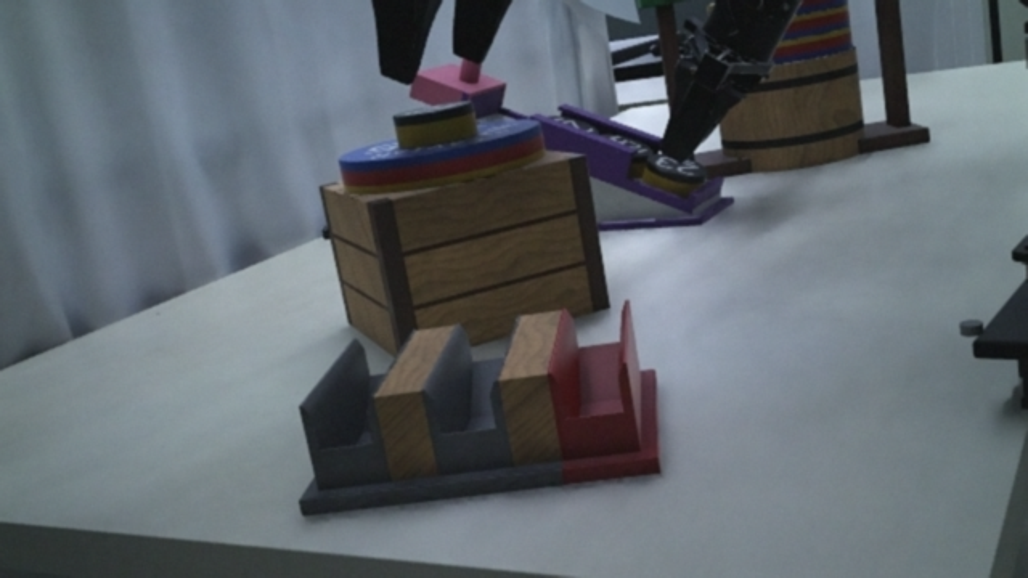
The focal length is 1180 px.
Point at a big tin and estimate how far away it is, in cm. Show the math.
Pixel: (384, 177)
Opposite edges: (342, 176), (542, 139)
Size in pixels = √((542 − 342)² + (176 − 139)²) = 203 px
Physical size ≈ 12.3 cm
Distance from the camera = focal length × physical size ÷ size in pixels = 1180 × 12.3 ÷ 203 = 71.5 cm
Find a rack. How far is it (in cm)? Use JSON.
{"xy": [461, 443], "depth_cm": 48.1}
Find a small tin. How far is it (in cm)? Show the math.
Pixel: (455, 118)
Opposite edges: (396, 133), (475, 117)
Size in pixels = √((475 − 396)² + (133 − 117)²) = 81 px
Physical size ≈ 4.9 cm
Distance from the camera = focal length × physical size ÷ size in pixels = 1180 × 4.9 ÷ 81 = 71.4 cm
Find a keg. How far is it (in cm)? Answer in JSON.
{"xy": [800, 127], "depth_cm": 106.2}
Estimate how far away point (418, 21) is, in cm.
65.1
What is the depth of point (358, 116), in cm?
124.1
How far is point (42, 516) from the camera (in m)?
0.545
